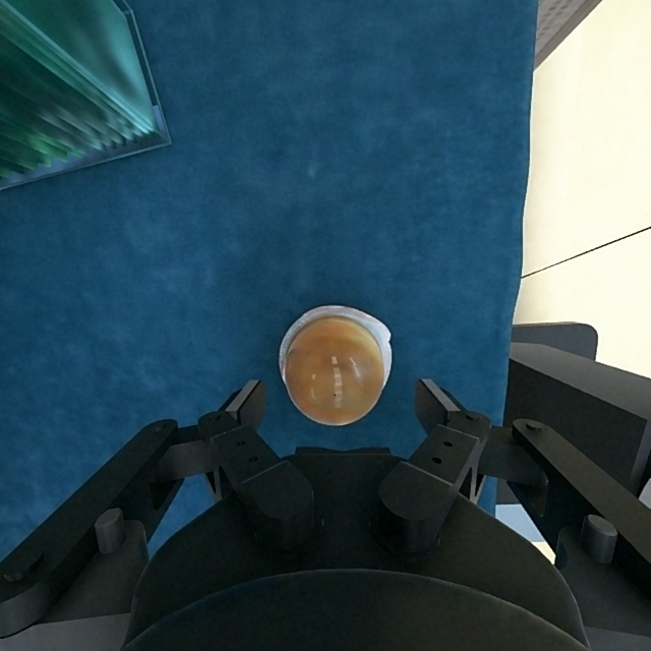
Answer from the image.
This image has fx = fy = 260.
Gripper-to-orange jelly cup alignment offset, please.
a) right 0 cm / up 3 cm b) right 0 cm / down 3 cm

a)

Point (x=255, y=182), relative to the gripper: left side or right side?
a) right b) left

b)

Homework: in the wrist camera image, how far above or below the gripper axis is point (x=268, y=140)?
a) up 16 cm b) down 16 cm

a)

Would lining up on point (x=268, y=140) mean heading right?
a) Yes b) No

b)

the 3d offset from hand to point (x=423, y=348) in hand frame
a) left 7 cm / up 1 cm / forward 6 cm b) right 7 cm / up 1 cm / forward 6 cm

b)

Homework: given the wrist camera view, must the robot's hand move up or down to point directly at point (x=255, y=182)?
a) down b) up

b)

How far forward, along the gripper's axis, is the orange jelly cup from the tips of the jaws in cm? No need to be exact.

1 cm

Give the along-axis distance from the fingertip plane to point (x=255, y=182).
a) 8 cm b) 6 cm

b)

